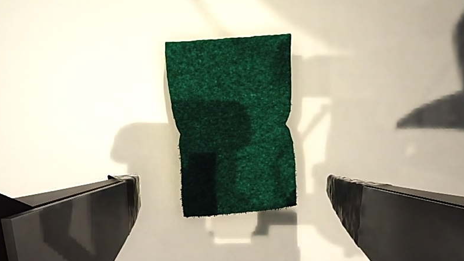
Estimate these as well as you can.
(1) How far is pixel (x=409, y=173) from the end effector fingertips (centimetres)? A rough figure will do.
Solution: ~15 cm
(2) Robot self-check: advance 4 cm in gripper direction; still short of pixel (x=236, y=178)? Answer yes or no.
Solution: no
